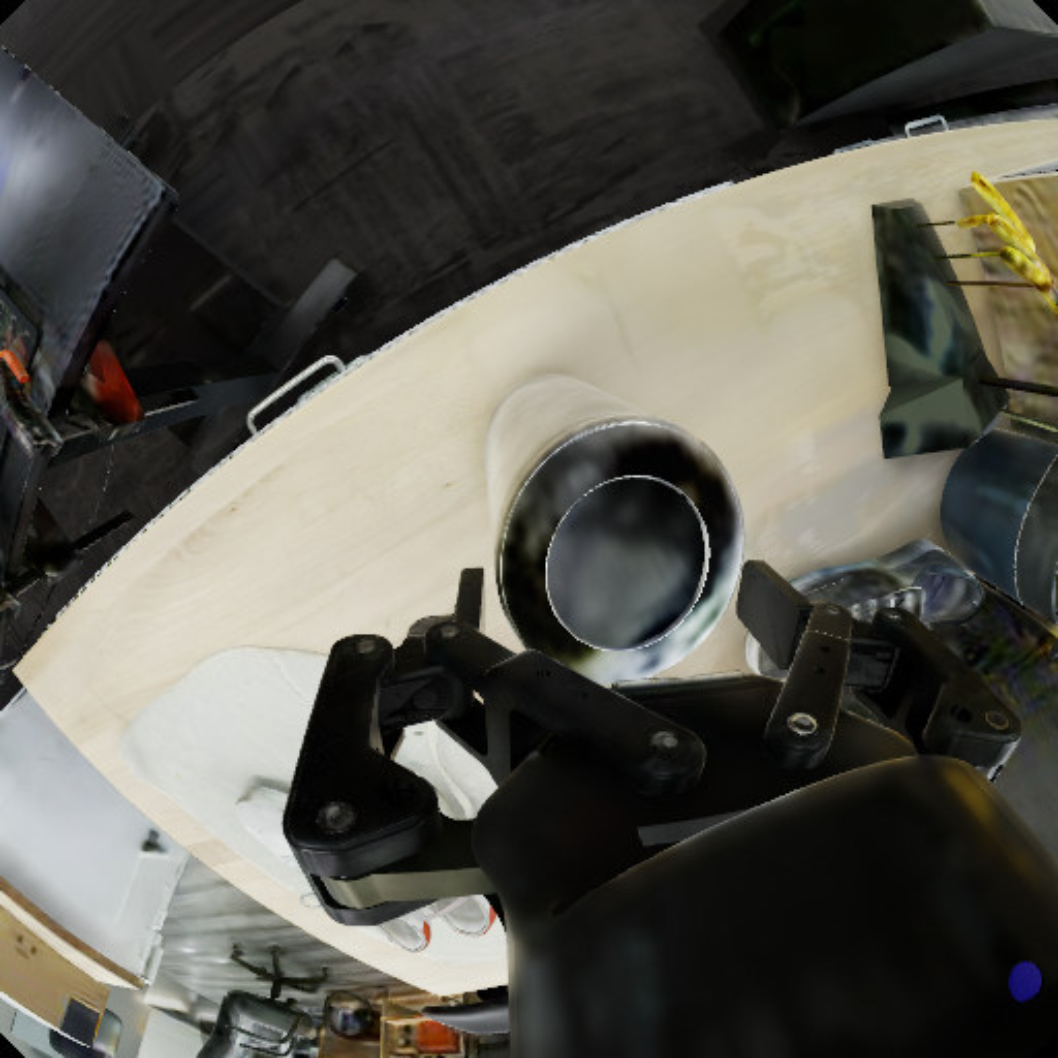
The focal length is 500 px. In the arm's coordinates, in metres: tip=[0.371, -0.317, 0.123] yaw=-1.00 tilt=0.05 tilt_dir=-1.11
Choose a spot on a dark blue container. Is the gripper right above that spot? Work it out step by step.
Dark blue container: pixel (1001, 484)
Where the gripper would land: (552, 475)
Gap right in the image ≈ 0.365 m
Gap up in the image ≈ 0.014 m
Image right, in the arm's axes = (cos(yaw), sin(yaw)) = (cos(-1.00), sin(-1.00)) = (0.540, -0.841)
Image up, in the arm's axes = (-sin(yaw), cos(yaw)) = (0.841, 0.540)
Move = gap right × image right + gap up × image up = 0.365 × (0.540, -0.841) + 0.014 × (0.841, 0.540) = (0.209, -0.299) m
New position = tip + move = (0.371, -0.317) + (0.209, -0.299) = (0.580, -0.616) m
Length of the move = √(0.209² + (-0.299)²) = 0.365 m
Lined up (within 0.02 m)? 0.365 ≥ 0.02, so no
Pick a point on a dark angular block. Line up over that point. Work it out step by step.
Dark angular block: pixel (928, 339)
Where the gripper would land: (552, 475)
Gap right in the image ≈ 0.268 m
Gap up in the image ≈ 0.112 m
Image right, in the arm's axes = (cos(yaw), sin(yaw)) = (cos(-1.00), sin(-1.00)) = (0.540, -0.841)
Image up, in the arm's axes = (-sin(yaw), cos(yaw)) = (0.841, 0.540)
Move = gap right × image right + gap up × image up = 0.268 × (0.540, -0.841) + 0.112 × (0.841, 0.540) = (0.239, -0.165) m
New position = tip + move = (0.371, -0.317) + (0.239, -0.165) = (0.610, -0.482) m
Length of the move = √(0.239² + (-0.165)²) = 0.290 m
Lined up before moving (within 0.02 m)? 0.290 ≥ 0.02, so no
